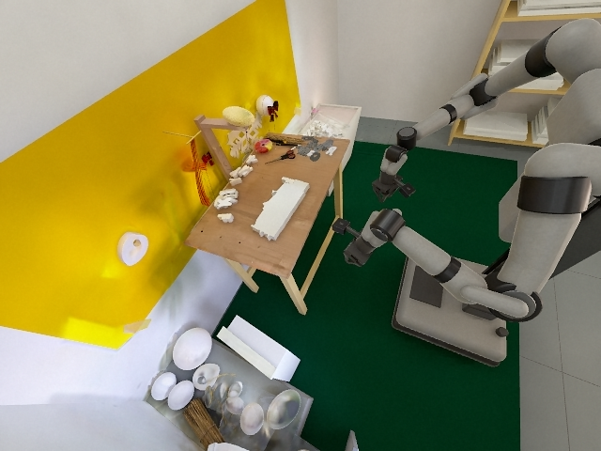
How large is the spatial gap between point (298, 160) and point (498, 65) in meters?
1.606

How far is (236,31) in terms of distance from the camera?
1.076 m

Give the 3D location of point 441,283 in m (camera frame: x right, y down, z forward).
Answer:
(0.318, 0.130, 0.527)

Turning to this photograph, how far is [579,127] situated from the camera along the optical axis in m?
0.439

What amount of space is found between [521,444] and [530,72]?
1.446 meters

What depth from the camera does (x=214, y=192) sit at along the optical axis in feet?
3.945

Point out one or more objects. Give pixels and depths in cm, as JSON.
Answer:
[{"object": "foam slab", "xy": [281, 213], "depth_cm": 97.3}, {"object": "white crate", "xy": [351, 130], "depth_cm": 191.2}, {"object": "large white egg", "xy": [196, 344], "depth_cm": 113.3}]

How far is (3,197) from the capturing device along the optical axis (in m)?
0.565

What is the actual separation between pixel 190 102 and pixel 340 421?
5.256 ft

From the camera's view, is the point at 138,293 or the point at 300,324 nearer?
the point at 138,293

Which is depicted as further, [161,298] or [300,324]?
[300,324]

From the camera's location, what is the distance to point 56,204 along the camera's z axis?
0.657 meters

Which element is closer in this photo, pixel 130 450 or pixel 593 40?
pixel 593 40

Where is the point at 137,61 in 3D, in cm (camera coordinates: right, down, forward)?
(-52.1, -52.4, 75.0)

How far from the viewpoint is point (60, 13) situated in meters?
0.577

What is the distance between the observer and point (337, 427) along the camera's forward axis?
1133 mm

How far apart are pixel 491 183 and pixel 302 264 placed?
159.6 cm

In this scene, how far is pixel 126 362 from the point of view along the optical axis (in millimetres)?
981
